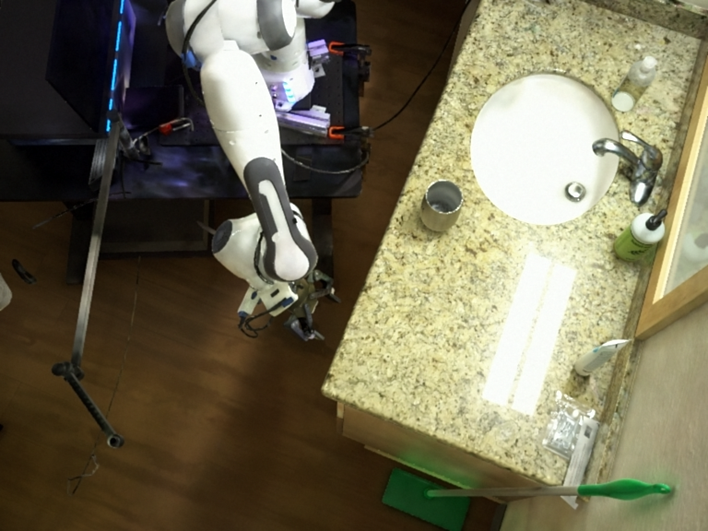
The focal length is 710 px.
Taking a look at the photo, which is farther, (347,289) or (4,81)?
(347,289)

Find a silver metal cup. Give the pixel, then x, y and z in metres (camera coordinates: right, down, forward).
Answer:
(437, 206), at (0.187, -0.133, 1.591)

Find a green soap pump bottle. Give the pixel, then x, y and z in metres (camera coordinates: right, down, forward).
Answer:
(638, 236), at (0.586, -0.060, 1.465)

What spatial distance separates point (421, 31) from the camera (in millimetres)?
2794

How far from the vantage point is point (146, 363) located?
7.532 feet

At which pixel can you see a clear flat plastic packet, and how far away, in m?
(567, 412), 1.441 m

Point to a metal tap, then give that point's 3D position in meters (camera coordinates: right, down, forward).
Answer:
(646, 179), at (0.659, -0.194, 1.598)

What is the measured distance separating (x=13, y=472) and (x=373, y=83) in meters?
1.81

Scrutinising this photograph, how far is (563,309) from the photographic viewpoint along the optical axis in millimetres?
1524

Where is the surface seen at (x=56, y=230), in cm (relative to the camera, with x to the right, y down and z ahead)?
(-102.6, -11.9, 245.2)

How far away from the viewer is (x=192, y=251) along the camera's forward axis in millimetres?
2375

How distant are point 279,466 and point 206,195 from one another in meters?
0.93

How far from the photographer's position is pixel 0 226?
2.45 m

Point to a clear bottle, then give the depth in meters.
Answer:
(619,100), 1.678 meters

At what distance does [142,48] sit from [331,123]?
0.55 metres

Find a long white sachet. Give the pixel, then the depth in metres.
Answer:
(587, 427), 1.426 metres

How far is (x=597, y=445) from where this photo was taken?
1.39 metres

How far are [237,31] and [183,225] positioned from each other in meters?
1.25

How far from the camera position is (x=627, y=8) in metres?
1.79

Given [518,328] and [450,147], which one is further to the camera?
[450,147]

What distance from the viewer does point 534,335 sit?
1502mm

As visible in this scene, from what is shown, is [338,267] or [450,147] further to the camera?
[338,267]

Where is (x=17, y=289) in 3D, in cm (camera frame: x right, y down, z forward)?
(-112.3, 7.9, 237.4)
